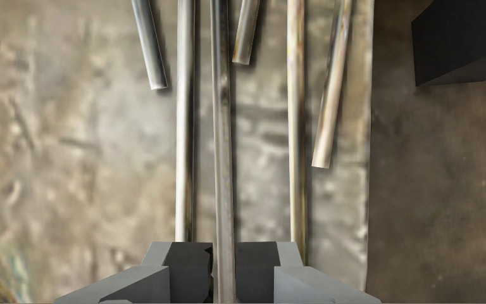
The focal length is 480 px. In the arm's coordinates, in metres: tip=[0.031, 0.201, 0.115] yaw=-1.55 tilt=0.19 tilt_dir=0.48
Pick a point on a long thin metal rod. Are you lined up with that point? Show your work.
Long thin metal rod: pixel (299, 215)
Going straight down, the gripper lands at: (241, 232)
Offset right in the picture ≈ 0.020 m
Offset up in the picture ≈ 0.008 m
Picture right, in the arm's axes = (cos(yaw), sin(yaw)) = (cos(-1.55), sin(-1.55)) = (0.021, -1.000)
Picture up, in the arm's axes = (-sin(yaw), cos(yaw)) = (1.000, 0.021)
Move = offset right · picture right + offset up · picture up = 0.020 · (0.021, -1.000) + 0.008 · (1.000, 0.021) = (0.008, -0.020) m
New position = tip + move = (0.031, 0.201) + (0.008, -0.020) = (0.039, 0.181) m
Distance to move = √(0.008² + (-0.020)²) = 0.022 m
Lined up (within 0.02 m)? 0.022 ≥ 0.02, so no
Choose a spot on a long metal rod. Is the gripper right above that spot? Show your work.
Long metal rod: pixel (186, 33)
Going straight down, the gripper lands at: (241, 232)
Offset right in the picture ≈ -0.019 m
Offset up in the picture ≈ 0.069 m
Picture right, in the arm's axes = (cos(yaw), sin(yaw)) = (cos(-1.55), sin(-1.55)) = (0.021, -1.000)
Picture up, in the arm's axes = (-sin(yaw), cos(yaw)) = (1.000, 0.021)
Move = offset right · picture right + offset up · picture up = -0.019 · (0.021, -1.000) + 0.069 · (1.000, 0.021) = (0.069, 0.020) m
New position = tip + move = (0.031, 0.201) + (0.069, 0.020) = (0.100, 0.221) m
Distance to move = √(0.069² + 0.020²) = 0.072 m
Lined up (within 0.02 m)? 0.072 ≥ 0.02, so no
